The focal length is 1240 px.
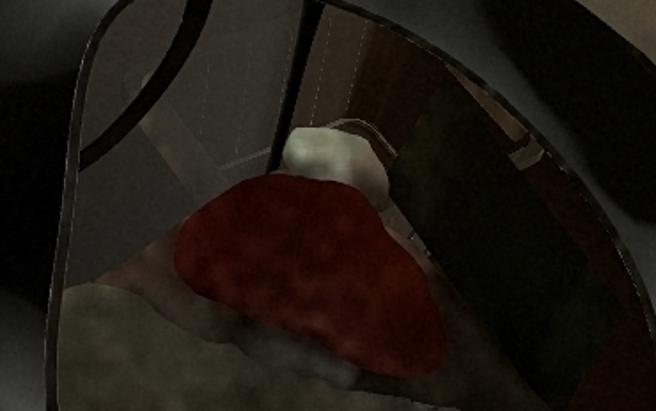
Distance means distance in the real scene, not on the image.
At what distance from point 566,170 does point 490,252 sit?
0.578 ft

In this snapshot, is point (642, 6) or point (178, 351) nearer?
point (178, 351)

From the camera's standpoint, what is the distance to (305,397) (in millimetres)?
566

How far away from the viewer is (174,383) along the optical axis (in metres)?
0.574

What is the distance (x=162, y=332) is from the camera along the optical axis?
0.591m

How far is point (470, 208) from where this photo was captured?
659 mm

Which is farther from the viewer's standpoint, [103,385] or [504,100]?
[103,385]

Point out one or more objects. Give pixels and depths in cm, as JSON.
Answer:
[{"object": "red garment", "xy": [288, 257], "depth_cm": 58.3}]

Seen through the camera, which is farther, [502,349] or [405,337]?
[502,349]

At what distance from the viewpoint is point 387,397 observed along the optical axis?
585 mm

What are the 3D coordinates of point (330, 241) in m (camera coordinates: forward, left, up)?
(0.585, -0.001, -0.017)

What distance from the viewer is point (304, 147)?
2.145 feet

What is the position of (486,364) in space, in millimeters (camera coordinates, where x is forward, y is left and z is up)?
(640, -82, -82)

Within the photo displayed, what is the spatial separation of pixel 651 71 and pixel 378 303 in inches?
6.33

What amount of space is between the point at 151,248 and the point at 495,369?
0.619ft

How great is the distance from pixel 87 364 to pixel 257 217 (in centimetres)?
10.6

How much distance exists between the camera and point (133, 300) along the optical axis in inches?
23.61

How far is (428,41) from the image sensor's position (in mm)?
505
